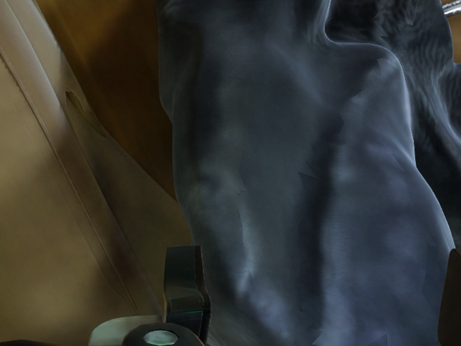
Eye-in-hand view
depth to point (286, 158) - 0.45 meters
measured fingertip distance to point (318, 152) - 0.32 meters
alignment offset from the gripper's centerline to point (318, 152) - right: 0.06 meters; down: 0.05 meters
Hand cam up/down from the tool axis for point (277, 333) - down
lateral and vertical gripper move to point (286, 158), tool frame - right: 0.04 meters; down: 0.05 meters
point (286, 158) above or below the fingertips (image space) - above
